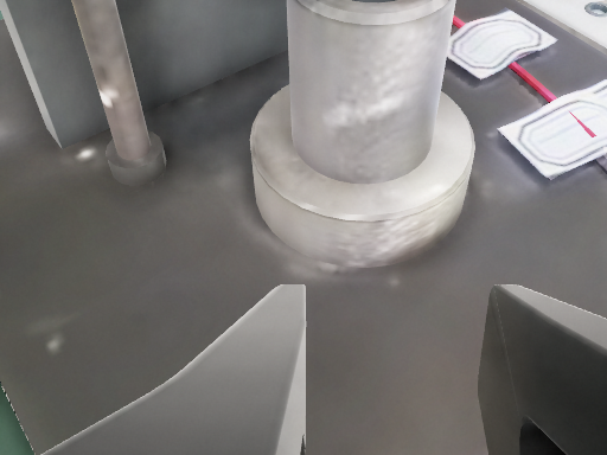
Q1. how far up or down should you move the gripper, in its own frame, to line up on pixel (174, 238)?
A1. down: 4.2 cm

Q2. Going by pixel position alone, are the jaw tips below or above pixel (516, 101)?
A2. below

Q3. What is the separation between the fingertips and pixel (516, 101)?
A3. 16.3 cm

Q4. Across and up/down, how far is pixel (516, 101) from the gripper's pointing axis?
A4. right: 5.7 cm / down: 1.9 cm

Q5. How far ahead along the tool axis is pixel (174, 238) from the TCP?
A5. 10.2 cm

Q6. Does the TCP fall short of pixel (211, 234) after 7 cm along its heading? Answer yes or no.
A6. yes

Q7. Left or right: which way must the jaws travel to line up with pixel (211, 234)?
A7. left

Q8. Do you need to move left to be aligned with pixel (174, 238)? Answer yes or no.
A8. yes

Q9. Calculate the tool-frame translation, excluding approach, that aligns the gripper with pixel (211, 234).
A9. left: 3.4 cm / down: 4.1 cm

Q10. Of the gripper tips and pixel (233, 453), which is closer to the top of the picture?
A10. the gripper tips

